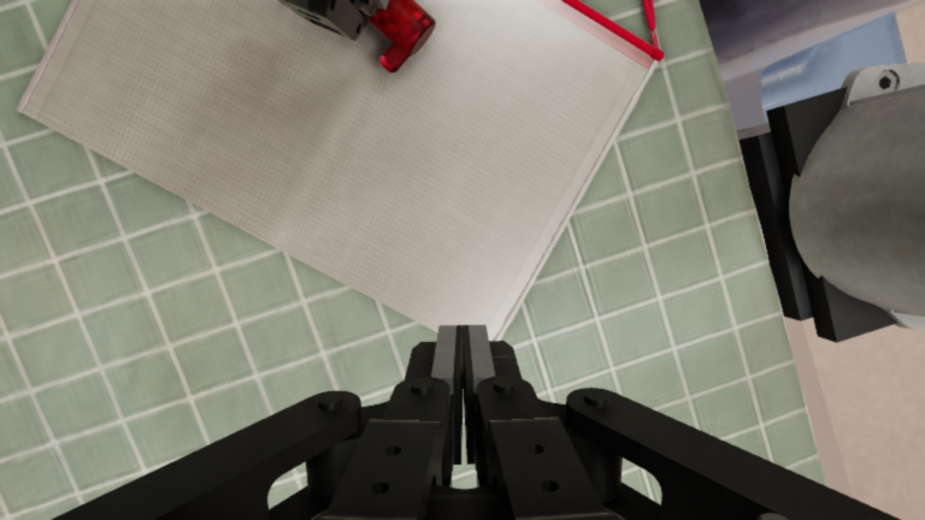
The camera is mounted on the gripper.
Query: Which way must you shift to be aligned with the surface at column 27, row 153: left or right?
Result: I'm going with left.
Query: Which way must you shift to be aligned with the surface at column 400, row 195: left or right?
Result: I'm going with left.
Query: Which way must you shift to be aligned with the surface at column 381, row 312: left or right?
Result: I'm going with left.
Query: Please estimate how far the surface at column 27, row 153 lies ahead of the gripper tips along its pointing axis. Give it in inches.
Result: About 8.3 in, forward only.
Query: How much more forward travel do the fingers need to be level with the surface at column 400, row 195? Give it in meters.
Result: Close to 0.222 m.
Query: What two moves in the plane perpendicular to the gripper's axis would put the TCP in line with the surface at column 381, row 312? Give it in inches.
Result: Move the gripper 2.2 in left and 2.3 in down.
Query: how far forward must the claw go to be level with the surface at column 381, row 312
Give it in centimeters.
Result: 21.2 cm or so.
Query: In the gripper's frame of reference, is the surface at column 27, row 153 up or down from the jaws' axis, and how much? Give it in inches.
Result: For the arm to point straight at the surface at column 27, row 153, its up/down shift in gripper coordinates is 1.9 in up.
